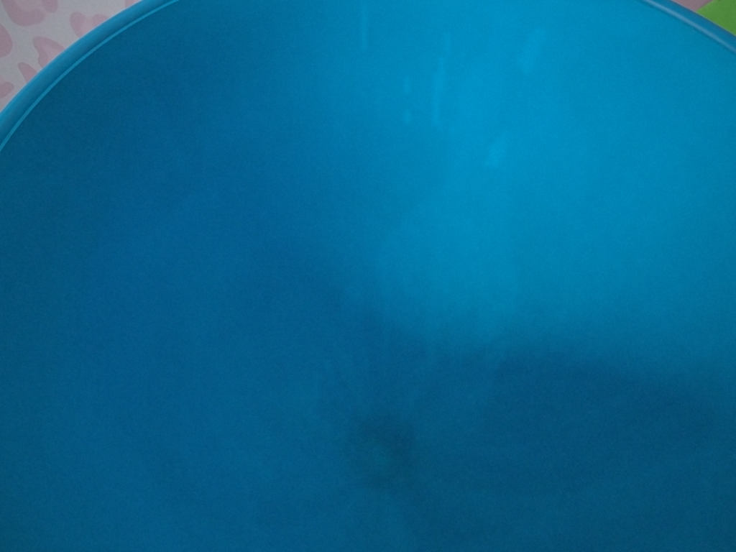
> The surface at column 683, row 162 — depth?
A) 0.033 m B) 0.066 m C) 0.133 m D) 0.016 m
B
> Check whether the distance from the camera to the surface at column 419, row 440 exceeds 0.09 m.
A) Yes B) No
A
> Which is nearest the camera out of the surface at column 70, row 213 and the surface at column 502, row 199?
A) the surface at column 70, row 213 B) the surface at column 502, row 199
A
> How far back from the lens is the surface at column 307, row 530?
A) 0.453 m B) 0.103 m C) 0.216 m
B
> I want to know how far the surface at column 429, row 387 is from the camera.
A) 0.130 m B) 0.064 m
A
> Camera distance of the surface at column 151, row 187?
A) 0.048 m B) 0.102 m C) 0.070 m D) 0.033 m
C
